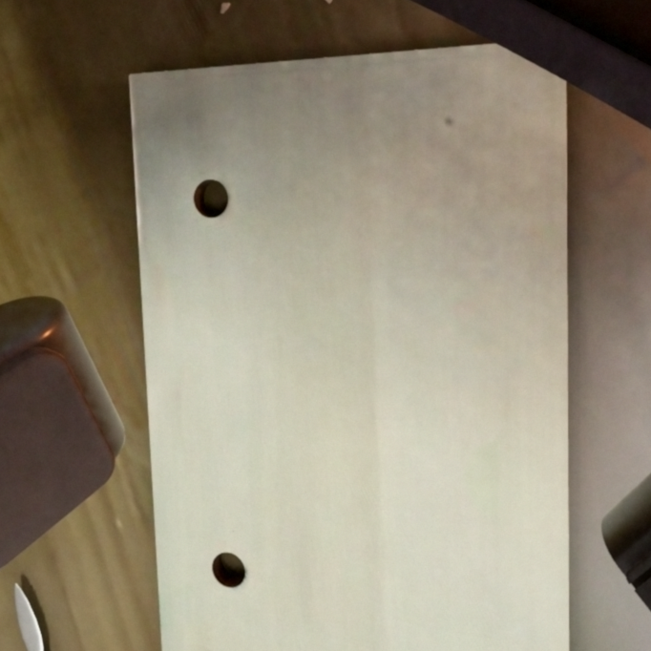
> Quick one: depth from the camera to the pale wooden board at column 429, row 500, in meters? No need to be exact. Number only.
0.17
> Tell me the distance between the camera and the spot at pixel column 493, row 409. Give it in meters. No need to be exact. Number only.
0.16
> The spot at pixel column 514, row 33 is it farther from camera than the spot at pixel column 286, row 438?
No.
